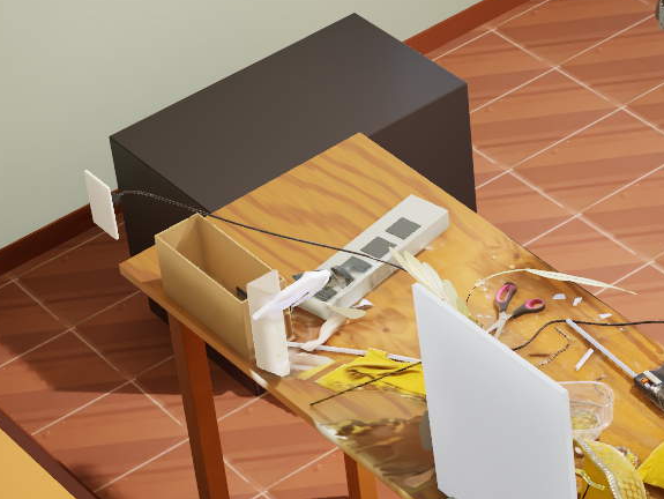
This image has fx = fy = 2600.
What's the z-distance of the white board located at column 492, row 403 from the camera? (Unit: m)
It's roughly 3.88 m from the lens.

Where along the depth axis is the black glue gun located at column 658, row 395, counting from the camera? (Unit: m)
About 4.28 m from the camera.

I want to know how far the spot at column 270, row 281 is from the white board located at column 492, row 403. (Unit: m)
About 0.61 m apart.

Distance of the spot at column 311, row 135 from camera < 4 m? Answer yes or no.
no

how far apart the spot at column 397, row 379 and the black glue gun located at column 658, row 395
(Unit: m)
Around 0.44 m, point to point.

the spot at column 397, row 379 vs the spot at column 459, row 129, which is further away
I'd go with the spot at column 459, row 129.

